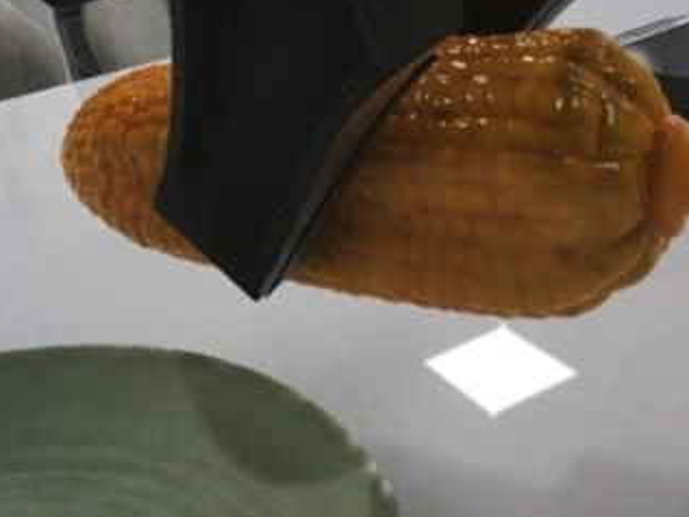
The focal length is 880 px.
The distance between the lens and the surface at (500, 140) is twelve centimetres.
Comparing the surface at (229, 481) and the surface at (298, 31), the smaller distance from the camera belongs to the surface at (298, 31).
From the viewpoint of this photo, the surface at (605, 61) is twelve centimetres away.
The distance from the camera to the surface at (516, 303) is thirteen centimetres.
